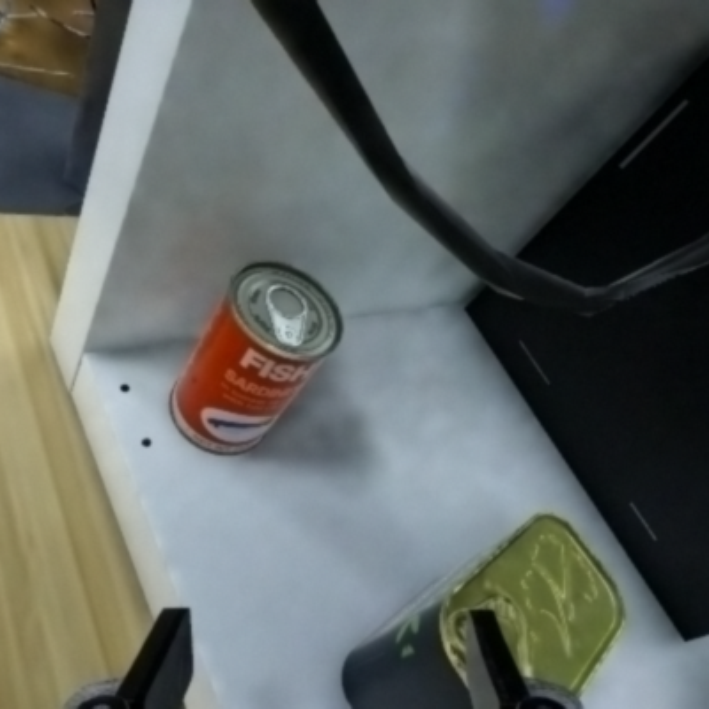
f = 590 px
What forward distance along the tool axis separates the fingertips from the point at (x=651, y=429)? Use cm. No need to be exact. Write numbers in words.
Twenty-one centimetres.
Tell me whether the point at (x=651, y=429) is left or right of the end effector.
Right.
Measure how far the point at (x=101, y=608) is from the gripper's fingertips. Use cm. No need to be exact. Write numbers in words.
Fifteen centimetres.
